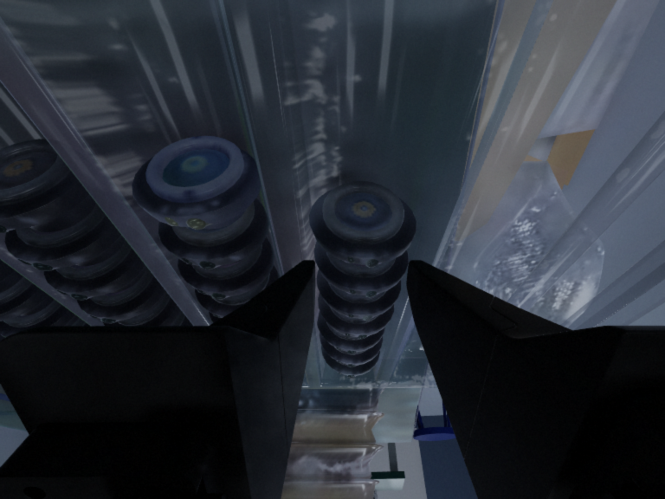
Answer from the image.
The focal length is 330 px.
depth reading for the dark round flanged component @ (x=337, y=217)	0.12 metres.
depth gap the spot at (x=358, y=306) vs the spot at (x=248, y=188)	0.04 metres.
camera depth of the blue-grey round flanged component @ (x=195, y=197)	0.09 metres.
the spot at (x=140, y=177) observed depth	0.10 metres.
